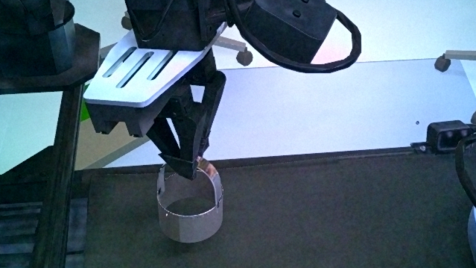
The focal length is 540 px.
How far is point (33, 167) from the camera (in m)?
0.564
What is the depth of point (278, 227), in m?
0.526
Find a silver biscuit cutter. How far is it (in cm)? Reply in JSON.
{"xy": [170, 226], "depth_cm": 44.9}
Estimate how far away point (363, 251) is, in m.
0.510
